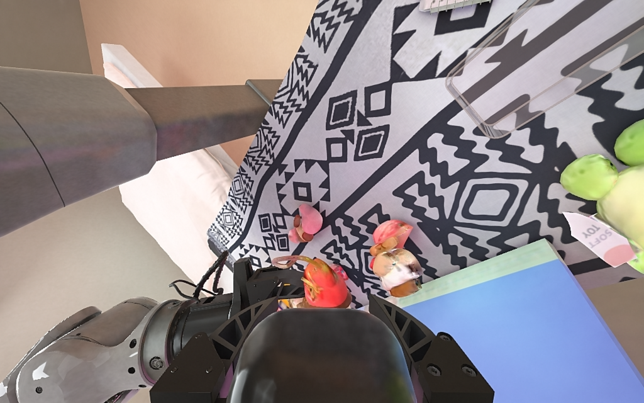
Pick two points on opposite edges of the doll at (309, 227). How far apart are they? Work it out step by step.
Real span ≈ 6.6 cm
Endpoints: (293, 220), (318, 231)
Span in the image = √((318 − 293)² + (231 − 220)²) = 27 px
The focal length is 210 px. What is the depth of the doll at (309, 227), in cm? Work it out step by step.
Distance = focal length × real span / span in the image = 210 × 6.6 / 27 = 51.3 cm
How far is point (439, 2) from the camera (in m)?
0.259
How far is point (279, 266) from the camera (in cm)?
18.0
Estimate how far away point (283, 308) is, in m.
0.667
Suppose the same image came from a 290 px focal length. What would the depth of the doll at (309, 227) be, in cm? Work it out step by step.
Distance = focal length × real span / span in the image = 290 × 6.6 / 27 = 70.9 cm
